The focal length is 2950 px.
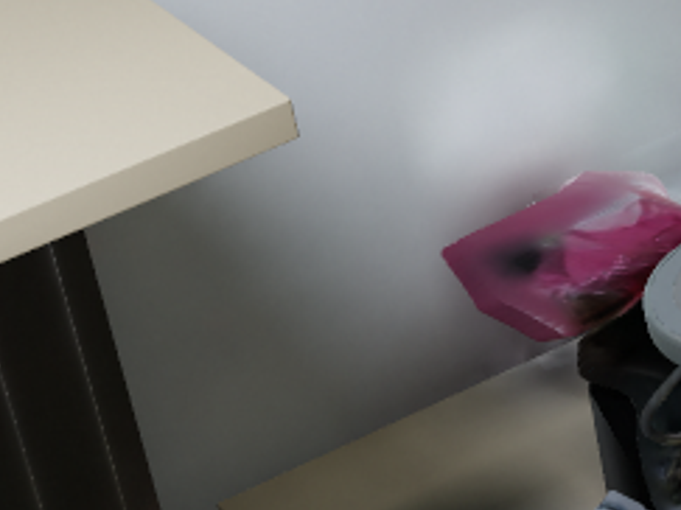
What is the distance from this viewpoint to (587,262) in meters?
2.58

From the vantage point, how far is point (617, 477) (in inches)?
101.88

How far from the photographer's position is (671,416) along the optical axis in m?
2.48

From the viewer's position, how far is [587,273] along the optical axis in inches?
100.95

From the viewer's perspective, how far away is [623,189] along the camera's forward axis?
8.715 feet

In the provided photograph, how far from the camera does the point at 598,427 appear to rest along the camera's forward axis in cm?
258.1

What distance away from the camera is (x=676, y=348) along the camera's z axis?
2.35 m
